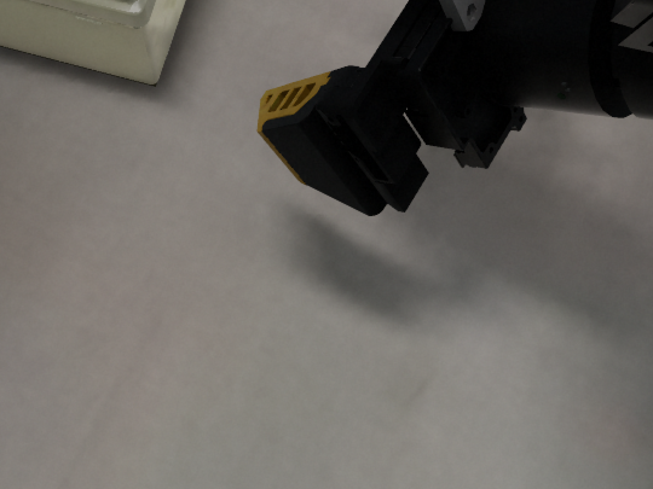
Report the depth value at the white dispenser base tray near column 15, row 15. Roughly is fine. 48 cm
What distance separates the white dispenser base tray near column 15, row 15 from the point at column 126, row 48? Roughly is fine. 6 cm
Tell me which of the point at column 126, row 48 and the point at column 607, row 77 is more distant from the lens. The point at column 126, row 48
Please tell me the depth of the point at column 48, row 3 as seen from the camera. Roughly is fine. 45 cm
i need the depth for the point at column 91, row 1
Roughly is fine. 44 cm
